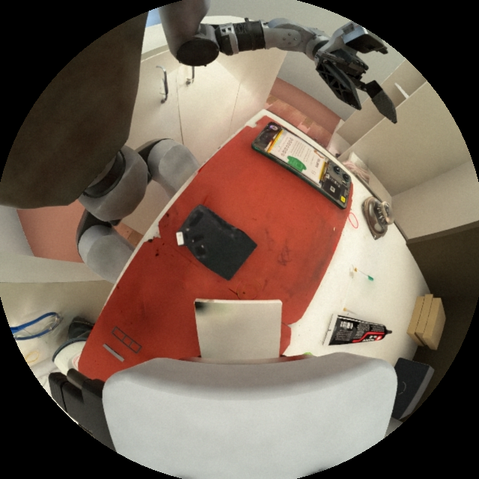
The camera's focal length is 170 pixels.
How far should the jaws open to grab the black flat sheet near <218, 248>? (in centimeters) 5.0 cm
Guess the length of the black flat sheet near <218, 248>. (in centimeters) 7.5 cm
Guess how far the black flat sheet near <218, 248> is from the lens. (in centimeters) 17.3 cm
